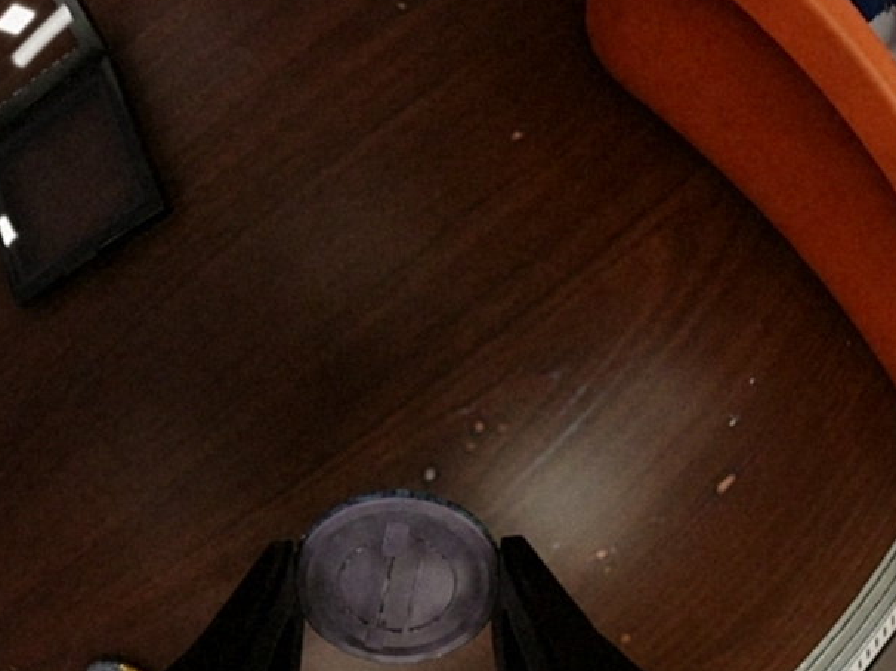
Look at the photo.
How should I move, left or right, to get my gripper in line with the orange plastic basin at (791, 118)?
Right.
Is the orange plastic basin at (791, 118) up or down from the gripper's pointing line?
Up.
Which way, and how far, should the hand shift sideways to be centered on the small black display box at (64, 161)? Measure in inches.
4.5 inches to the left.
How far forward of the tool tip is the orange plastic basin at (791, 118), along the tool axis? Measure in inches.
1.9 inches.
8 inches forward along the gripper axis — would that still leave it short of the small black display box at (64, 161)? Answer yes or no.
No.
